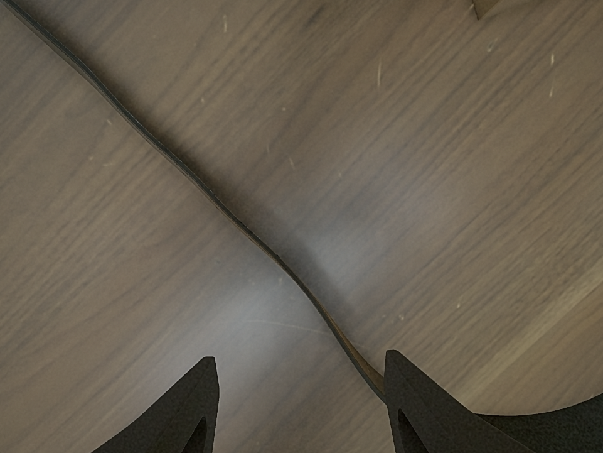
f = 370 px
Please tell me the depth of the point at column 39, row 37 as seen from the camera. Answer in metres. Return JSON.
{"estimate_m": 0.193}
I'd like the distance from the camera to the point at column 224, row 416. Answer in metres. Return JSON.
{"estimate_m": 0.218}
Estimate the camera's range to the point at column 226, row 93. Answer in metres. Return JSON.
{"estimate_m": 0.203}
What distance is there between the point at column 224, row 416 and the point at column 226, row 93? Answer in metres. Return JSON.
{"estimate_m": 0.186}
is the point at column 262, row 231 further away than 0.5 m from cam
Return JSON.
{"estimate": false}
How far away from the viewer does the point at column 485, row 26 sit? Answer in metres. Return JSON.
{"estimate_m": 0.203}
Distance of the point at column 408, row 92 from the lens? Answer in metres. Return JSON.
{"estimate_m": 0.205}
